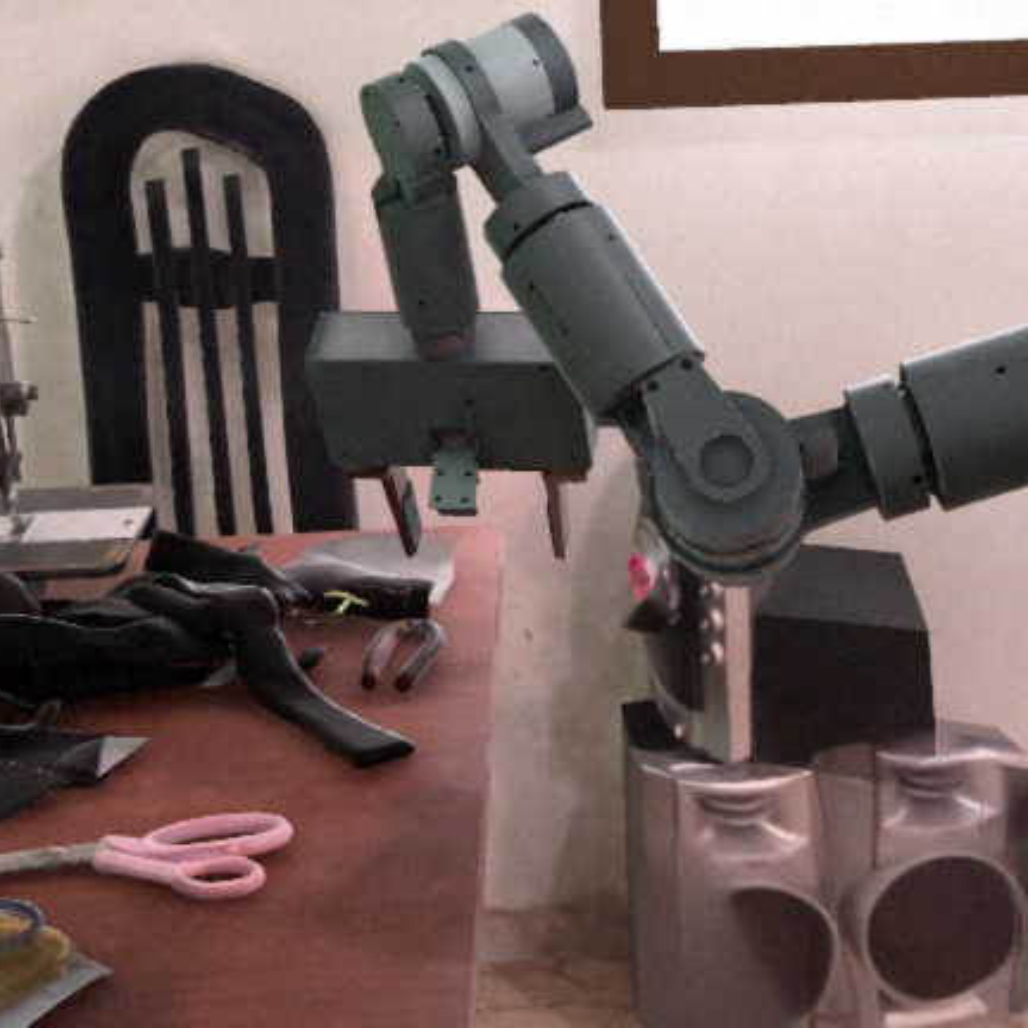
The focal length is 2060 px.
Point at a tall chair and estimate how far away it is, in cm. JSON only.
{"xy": [203, 93], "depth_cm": 218.2}
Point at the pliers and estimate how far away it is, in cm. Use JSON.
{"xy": [434, 646], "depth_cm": 133.3}
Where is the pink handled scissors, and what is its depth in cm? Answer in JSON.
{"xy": [153, 855], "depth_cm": 106.8}
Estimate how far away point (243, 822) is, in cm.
109.7
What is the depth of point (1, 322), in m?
1.336
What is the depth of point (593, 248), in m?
1.023
